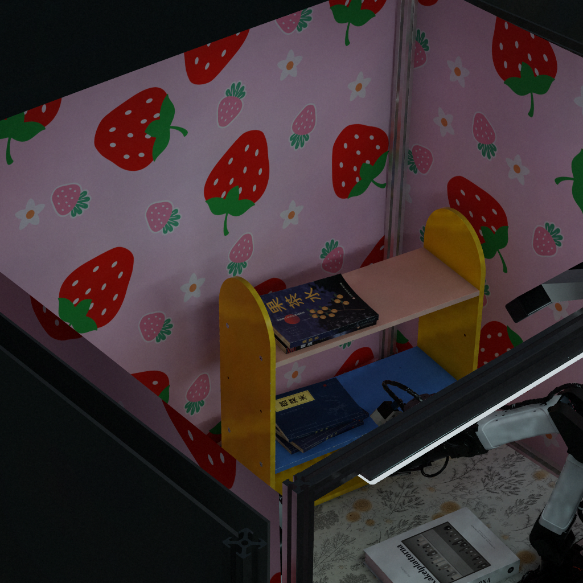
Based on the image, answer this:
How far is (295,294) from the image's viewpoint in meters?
3.285

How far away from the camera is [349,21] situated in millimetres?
3341

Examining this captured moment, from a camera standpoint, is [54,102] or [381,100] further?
[381,100]

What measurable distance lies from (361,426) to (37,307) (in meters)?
1.163

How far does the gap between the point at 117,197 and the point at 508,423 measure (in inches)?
33.31

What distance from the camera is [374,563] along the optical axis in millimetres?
3255

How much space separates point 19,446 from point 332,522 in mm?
1082

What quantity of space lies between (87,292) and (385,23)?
2.748ft

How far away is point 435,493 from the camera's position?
346.7 cm

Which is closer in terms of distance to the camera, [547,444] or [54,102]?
[54,102]

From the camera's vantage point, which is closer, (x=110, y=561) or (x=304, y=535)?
(x=304, y=535)

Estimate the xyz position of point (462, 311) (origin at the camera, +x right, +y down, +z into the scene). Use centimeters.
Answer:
(35.6, 4.2, 345.8)

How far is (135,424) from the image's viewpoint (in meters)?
2.241

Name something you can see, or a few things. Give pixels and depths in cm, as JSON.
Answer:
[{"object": "dark blue book", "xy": [305, 444], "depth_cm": 334.2}, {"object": "dark purple book", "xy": [302, 317], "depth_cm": 323.9}]

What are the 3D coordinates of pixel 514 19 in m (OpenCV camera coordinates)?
(0.447, -0.545, 3.325)

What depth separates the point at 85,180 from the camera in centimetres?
305.1

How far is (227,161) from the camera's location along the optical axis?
328.7 cm

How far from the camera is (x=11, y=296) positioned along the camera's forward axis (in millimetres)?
2468
